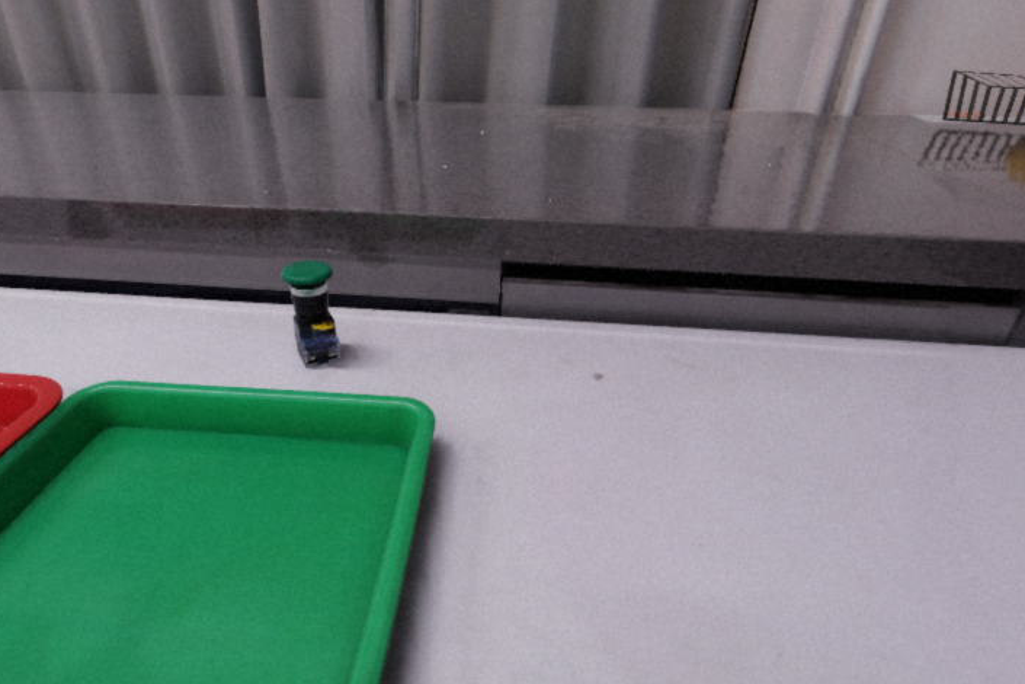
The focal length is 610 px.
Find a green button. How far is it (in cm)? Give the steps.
Location: (313, 293)
Edge pixels: (303, 260), (326, 363)
Apparent span = sqrt((326 - 303)^2 + (363 - 260)^2) = 106 px
True span: about 8.3 cm
Depth = focal length * true span / apparent span = 610 * 8.3 / 106 = 47.8 cm
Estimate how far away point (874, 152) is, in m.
0.729
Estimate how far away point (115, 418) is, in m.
0.413
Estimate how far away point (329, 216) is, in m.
0.526
